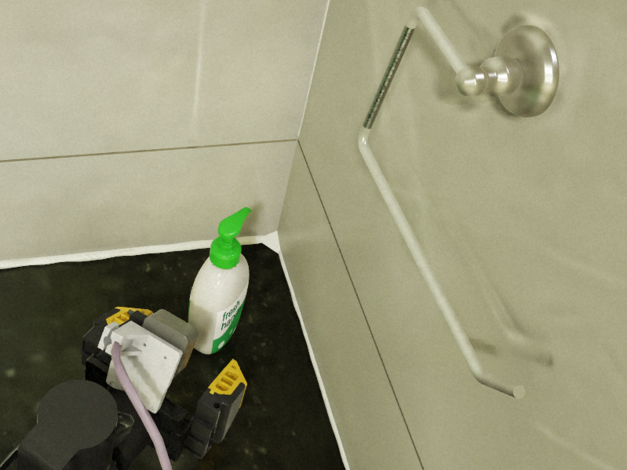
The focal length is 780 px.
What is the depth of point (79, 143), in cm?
75.7
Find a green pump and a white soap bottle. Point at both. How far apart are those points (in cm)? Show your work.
Green pump: at (229, 255), depth ≈ 71.5 cm
White soap bottle: at (213, 311), depth ≈ 74.1 cm
Difference across the image ≈ 5.8 cm
Depth difference = 74.1 - 71.5 = 2.6 cm
Straight-line distance = √(difference across the image² + depth difference²) = √(5.8² + 2.6²) = 6.4 cm
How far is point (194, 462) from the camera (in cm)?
72.9
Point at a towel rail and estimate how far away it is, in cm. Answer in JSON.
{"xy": [530, 94], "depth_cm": 39.5}
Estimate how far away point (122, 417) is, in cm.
56.0
